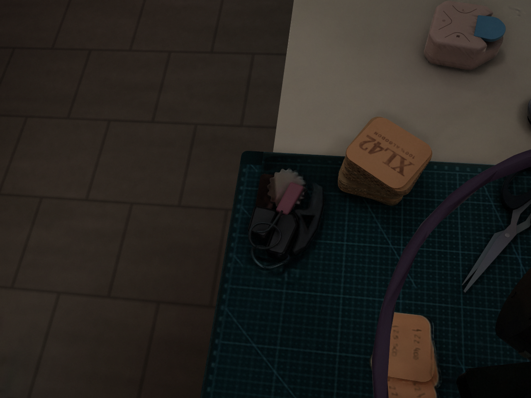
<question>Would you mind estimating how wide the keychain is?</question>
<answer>about 6.3 cm</answer>
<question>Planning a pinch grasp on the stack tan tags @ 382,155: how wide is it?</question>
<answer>about 5.9 cm</answer>
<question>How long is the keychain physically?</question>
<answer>about 9.8 cm</answer>
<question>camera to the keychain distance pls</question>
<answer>about 53.7 cm</answer>
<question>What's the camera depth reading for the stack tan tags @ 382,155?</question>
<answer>about 48.8 cm</answer>
